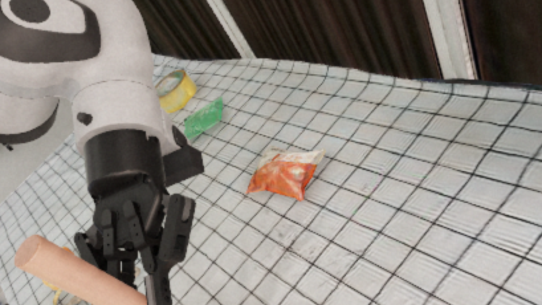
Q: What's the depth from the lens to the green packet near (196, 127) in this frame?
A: About 905 mm
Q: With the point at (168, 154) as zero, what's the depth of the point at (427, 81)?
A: About 193 mm
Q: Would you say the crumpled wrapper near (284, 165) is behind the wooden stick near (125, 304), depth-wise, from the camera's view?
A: Yes
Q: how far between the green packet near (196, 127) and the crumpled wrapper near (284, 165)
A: About 308 mm
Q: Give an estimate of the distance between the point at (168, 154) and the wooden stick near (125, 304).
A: About 182 mm
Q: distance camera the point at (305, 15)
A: About 887 mm
